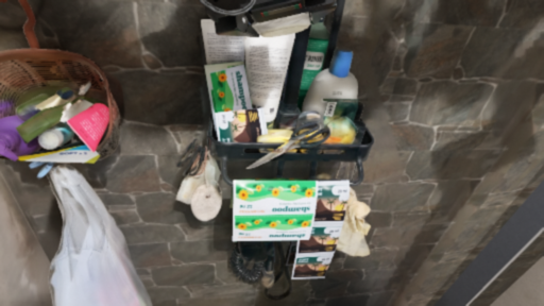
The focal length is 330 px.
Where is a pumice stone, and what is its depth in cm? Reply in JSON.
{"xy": [201, 201], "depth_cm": 61.4}
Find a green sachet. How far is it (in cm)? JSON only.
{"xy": [223, 87], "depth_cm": 52.6}
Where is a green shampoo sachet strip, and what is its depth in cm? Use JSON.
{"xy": [281, 200], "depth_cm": 53.5}
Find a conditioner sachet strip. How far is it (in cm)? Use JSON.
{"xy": [321, 248], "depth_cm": 62.1}
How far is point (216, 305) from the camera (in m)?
1.13
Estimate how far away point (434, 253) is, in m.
1.15
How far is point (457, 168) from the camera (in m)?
0.87
